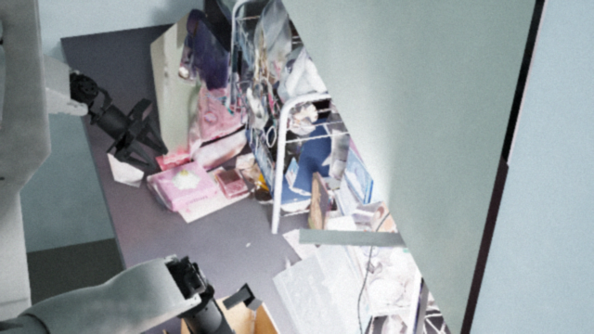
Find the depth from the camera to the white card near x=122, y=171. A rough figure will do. approx. 9 ft
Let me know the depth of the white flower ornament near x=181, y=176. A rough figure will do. approx. 9 ft
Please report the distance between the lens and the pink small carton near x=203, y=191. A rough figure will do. approx. 9 ft
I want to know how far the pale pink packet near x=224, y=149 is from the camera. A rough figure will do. approx. 10 ft
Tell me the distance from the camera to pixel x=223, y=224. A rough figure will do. approx. 9 ft
